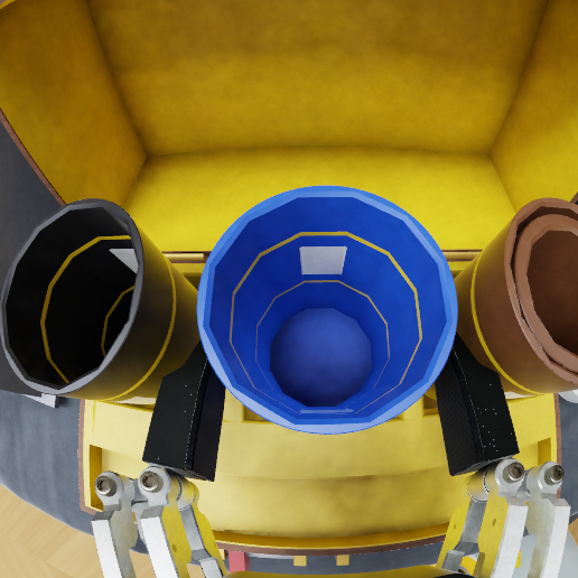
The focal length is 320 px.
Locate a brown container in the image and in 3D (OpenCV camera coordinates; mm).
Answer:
(497, 325), at (59, 12, 77)

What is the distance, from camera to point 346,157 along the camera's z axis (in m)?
0.183

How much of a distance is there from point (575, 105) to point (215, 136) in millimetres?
206

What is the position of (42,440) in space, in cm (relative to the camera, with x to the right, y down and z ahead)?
(-19.3, 12.3, 17.9)

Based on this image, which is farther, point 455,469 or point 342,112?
point 342,112

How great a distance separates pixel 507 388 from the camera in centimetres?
8.7

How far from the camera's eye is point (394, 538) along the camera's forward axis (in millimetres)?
112

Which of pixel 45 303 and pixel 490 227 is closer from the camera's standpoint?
pixel 45 303

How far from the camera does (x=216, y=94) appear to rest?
0.156 meters

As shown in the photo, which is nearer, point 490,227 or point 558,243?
point 558,243

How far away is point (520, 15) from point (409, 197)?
0.416 ft

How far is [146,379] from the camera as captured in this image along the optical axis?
9.3 centimetres

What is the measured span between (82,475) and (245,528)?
0.289ft

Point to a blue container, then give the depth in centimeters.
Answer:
(374,305), 13.8 centimeters

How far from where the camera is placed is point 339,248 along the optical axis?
11.4cm

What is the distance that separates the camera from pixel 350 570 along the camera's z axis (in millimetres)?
150

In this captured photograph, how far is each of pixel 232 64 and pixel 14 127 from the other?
114mm

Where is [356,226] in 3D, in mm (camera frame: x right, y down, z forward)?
(21, -19, 96)

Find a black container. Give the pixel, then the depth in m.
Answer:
(89, 305), 0.131 m

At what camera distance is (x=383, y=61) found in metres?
0.131
